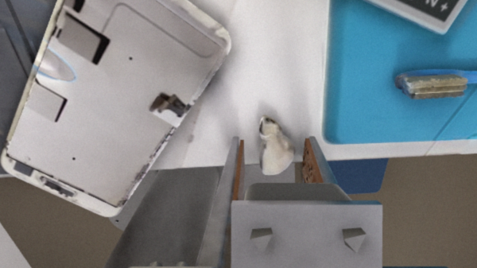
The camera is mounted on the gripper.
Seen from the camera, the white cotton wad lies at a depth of 6 inches.
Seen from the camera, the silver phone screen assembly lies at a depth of 5 inches.
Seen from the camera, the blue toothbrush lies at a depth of 5 inches.
